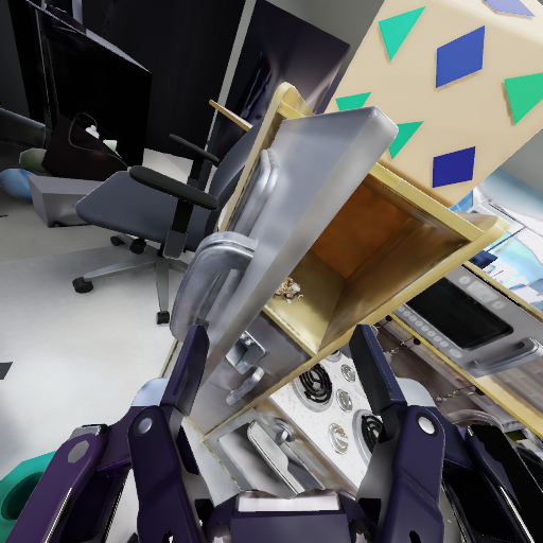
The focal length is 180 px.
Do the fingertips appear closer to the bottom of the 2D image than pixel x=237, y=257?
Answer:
yep
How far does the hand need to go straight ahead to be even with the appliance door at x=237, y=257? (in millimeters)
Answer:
6 millimeters
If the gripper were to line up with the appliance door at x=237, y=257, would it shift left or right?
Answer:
left
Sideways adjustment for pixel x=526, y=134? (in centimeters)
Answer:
right: 20.7 centimeters
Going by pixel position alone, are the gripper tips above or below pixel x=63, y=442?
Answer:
above
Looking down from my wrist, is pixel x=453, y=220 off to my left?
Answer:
nope
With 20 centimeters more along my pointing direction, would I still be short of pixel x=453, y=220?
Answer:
nope
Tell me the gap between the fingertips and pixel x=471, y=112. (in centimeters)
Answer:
24.6 centimeters
